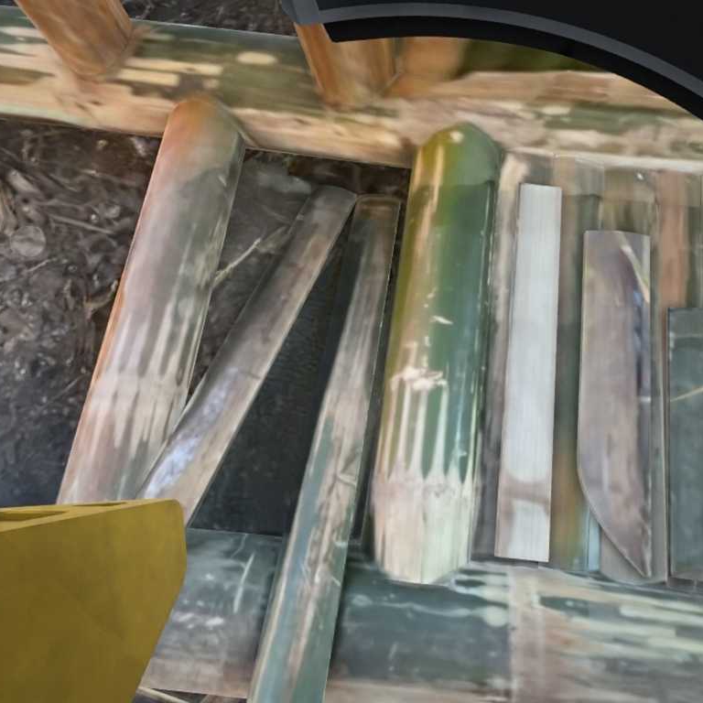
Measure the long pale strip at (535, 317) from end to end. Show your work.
Actual size ≈ 31.7 cm
Edges: (521, 559), (544, 186)
Size in the image = sqrt((544 - 521)^2 + (559 - 186)^2) = 374 px
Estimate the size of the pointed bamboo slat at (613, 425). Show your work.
Actual size ≈ 26.0 cm
Edges: (612, 230), (614, 544)
Size in the image = sqrt((614 - 612)^2 + (544 - 230)^2) = 314 px
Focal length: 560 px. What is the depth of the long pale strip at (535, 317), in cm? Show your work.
Distance from the camera = focal length * actual size / size in the image = 560 * 31.7 / 374 = 47.5 cm
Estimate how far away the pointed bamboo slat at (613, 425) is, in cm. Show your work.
Distance from the camera = focal length * actual size / size in the image = 560 * 26.0 / 314 = 46.4 cm
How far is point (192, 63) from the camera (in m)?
0.53
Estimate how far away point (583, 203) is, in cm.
51.3
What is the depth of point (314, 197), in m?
0.60
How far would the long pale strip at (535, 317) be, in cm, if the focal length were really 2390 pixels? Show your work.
Distance from the camera = focal length * actual size / size in the image = 2390 * 31.7 / 374 = 202.6 cm
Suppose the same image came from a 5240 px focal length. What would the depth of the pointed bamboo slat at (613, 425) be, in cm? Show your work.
Distance from the camera = focal length * actual size / size in the image = 5240 * 26.0 / 314 = 433.9 cm
